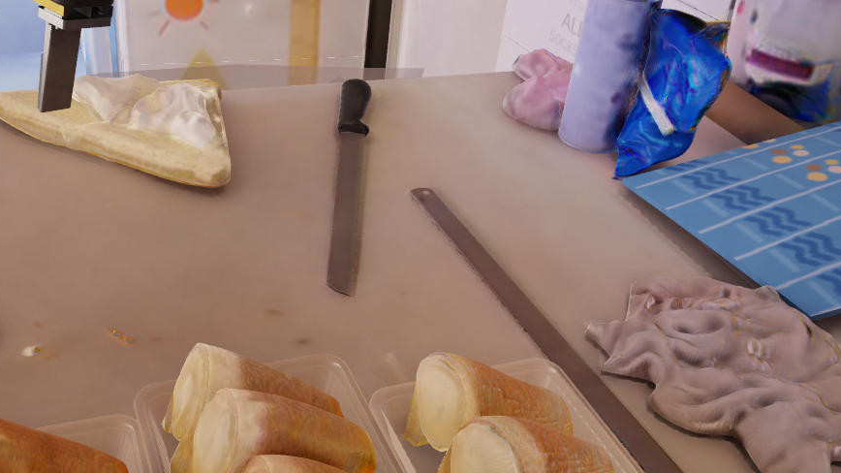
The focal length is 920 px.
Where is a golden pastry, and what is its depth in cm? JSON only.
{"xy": [170, 120], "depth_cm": 81.0}
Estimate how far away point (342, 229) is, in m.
0.746
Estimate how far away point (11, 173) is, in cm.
77.6
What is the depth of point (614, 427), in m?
0.586
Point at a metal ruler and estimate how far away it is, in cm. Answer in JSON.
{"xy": [483, 266], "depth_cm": 72.5}
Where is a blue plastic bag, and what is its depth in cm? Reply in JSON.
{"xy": [680, 50], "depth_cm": 83.4}
